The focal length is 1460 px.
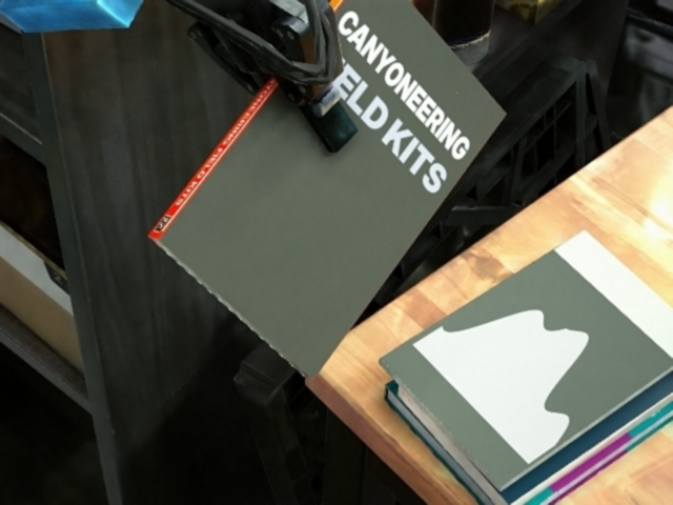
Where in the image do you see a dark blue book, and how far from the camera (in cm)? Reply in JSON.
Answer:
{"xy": [515, 491], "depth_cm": 112.4}

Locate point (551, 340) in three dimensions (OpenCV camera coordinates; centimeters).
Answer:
(17.7, 7.2, 120.1)

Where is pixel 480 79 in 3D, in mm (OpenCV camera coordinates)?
(177, -213, 1803)

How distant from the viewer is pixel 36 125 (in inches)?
48.59

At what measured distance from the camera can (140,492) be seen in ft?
5.468

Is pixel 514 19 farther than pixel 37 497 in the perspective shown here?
No

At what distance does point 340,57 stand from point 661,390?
1.634 feet

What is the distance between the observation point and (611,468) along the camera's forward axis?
1.187 meters

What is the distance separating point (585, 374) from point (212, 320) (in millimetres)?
518

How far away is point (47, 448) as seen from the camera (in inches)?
85.80

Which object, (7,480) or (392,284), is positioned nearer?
(392,284)

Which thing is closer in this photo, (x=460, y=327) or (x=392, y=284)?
(x=460, y=327)

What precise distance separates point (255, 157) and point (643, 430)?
0.491 metres

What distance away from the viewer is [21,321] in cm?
158.6

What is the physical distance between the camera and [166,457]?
1.671 meters

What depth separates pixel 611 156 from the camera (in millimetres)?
1405

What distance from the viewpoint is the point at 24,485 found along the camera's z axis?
213.9cm

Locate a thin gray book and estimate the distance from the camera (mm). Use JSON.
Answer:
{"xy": [536, 348], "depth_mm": 1196}

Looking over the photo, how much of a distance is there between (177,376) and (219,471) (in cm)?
27.5
